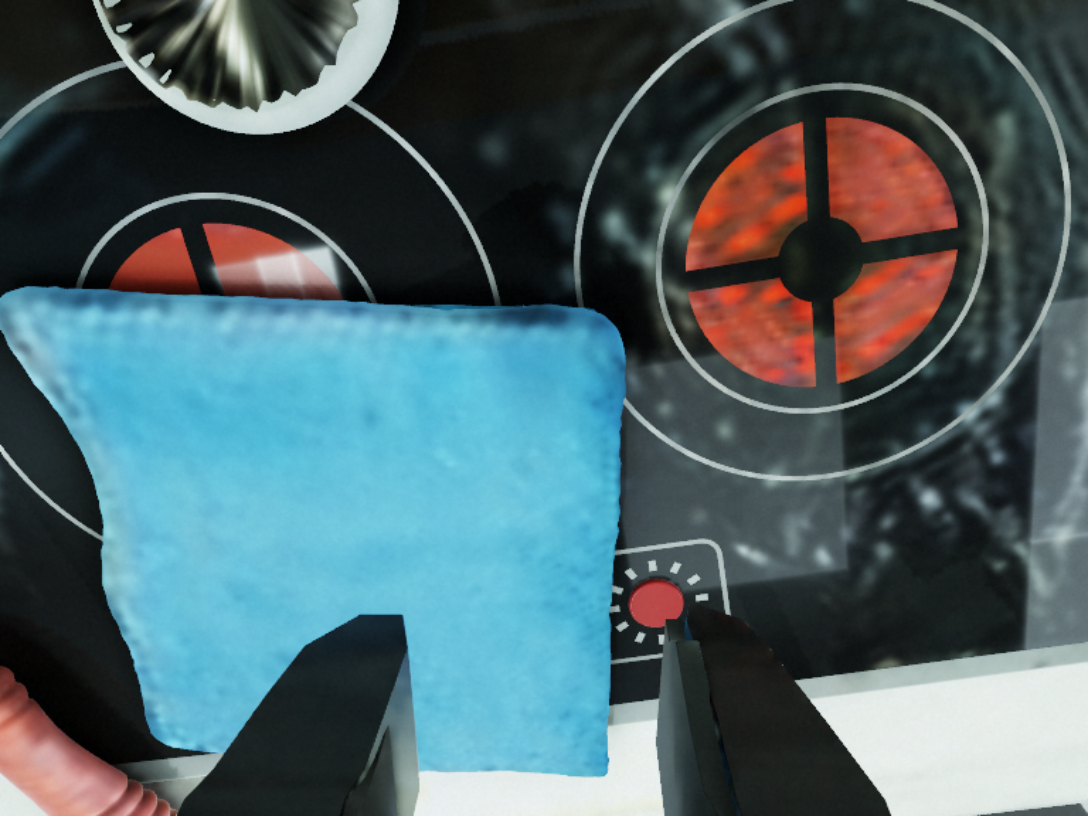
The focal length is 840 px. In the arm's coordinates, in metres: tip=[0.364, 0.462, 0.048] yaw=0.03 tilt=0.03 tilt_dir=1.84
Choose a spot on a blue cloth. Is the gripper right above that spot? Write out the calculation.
Blue cloth: pixel (228, 564)
Going straight down, the gripper lands at: (543, 479)
Gap right in the image ≈ -0.065 m
Gap up in the image ≈ -0.020 m
Image right, in the arm's axes = (cos(yaw), sin(yaw)) = (cos(0.03), sin(0.03)) = (1.000, 0.030)
Image up, in the arm's axes = (-sin(yaw), cos(yaw)) = (-0.030, 1.000)
Move = gap right × image right + gap up × image up = -0.065 × (1.000, 0.030) + (-0.020) × (-0.030, 1.000) = (-0.064, -0.022) m
New position = tip + move = (0.364, 0.462) + (-0.064, -0.022) = (0.300, 0.440) m
Length of the move = √((-0.064)² + (-0.022)²) = 0.068 m
Lined up (within 0.02 m)? 0.068 ≥ 0.02, so no
